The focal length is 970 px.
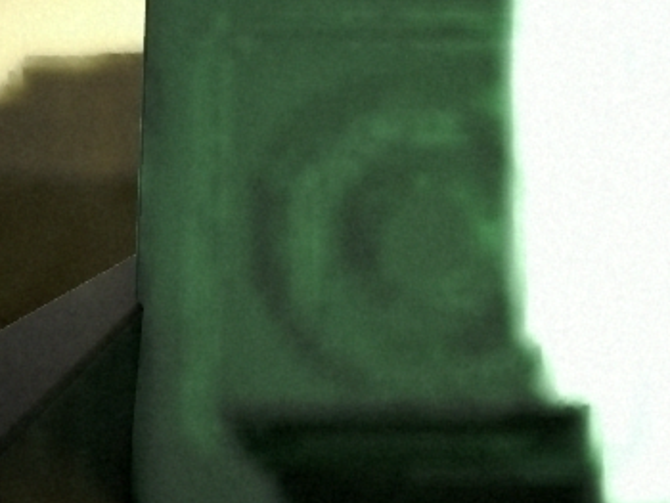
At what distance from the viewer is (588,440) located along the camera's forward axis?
89 millimetres

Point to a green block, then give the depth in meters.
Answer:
[446,201], 0.090 meters

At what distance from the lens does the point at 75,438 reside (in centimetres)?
7.4

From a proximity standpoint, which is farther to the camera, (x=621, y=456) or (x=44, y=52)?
(x=44, y=52)

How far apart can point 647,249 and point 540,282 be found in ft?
0.03

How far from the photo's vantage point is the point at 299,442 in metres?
0.09

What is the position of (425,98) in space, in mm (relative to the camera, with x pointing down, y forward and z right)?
(-14, 91, 9)

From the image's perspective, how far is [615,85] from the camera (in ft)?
0.30

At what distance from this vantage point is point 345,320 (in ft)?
0.29

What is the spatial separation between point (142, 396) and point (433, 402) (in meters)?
0.03

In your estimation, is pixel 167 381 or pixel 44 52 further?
pixel 44 52

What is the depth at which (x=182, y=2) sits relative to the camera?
0.09 m

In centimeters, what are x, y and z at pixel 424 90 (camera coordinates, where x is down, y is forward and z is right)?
(-1.5, 9.1, 0.8)

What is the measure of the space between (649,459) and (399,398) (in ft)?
0.07

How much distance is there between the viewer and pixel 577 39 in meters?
0.09

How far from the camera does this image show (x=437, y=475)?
0.09 m

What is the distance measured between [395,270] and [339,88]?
0.02 m

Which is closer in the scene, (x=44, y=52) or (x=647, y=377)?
(x=647, y=377)
